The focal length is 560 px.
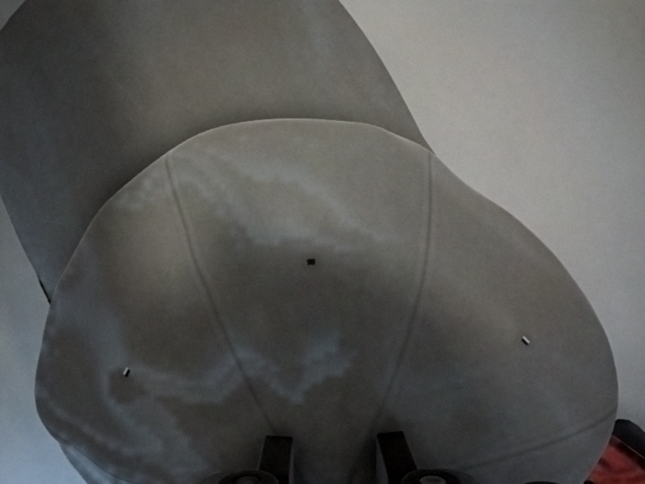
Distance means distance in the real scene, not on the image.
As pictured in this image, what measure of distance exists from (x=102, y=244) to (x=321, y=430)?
9.1cm

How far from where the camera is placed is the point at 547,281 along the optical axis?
174 millimetres

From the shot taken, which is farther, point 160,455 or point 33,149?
point 33,149

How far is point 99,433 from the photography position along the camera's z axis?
0.488ft

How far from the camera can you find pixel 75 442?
0.504 feet

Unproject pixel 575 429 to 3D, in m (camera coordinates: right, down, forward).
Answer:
(0.068, 0.051, 0.151)

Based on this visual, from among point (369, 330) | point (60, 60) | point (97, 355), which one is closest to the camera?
point (369, 330)

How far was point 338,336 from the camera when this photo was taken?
13.6 centimetres

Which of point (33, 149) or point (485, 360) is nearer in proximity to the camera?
point (485, 360)

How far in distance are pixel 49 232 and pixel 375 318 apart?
0.471 feet

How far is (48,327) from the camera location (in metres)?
0.18

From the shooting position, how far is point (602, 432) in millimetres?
156

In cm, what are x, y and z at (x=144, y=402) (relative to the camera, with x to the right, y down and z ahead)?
(-4.6, 4.1, 14.4)

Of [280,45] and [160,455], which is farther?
[280,45]

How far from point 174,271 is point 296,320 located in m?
0.04

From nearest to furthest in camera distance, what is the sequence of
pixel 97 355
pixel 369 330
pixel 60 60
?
pixel 369 330 → pixel 97 355 → pixel 60 60

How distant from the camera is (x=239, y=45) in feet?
0.65

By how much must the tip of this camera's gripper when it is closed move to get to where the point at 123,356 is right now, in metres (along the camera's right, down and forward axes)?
(-0.057, -0.025, 0.003)

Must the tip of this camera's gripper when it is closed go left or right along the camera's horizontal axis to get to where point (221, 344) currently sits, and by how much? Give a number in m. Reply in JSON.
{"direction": "left", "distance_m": 0.029}

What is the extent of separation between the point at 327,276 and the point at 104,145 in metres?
0.11

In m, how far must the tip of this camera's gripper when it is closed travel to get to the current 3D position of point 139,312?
0.07

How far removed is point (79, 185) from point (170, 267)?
7.3cm

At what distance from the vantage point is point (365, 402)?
0.439ft

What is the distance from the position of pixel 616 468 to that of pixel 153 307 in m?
0.26

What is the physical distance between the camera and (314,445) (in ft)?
0.44

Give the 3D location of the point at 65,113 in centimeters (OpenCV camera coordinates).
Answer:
(-9.3, -4.6, 20.1)
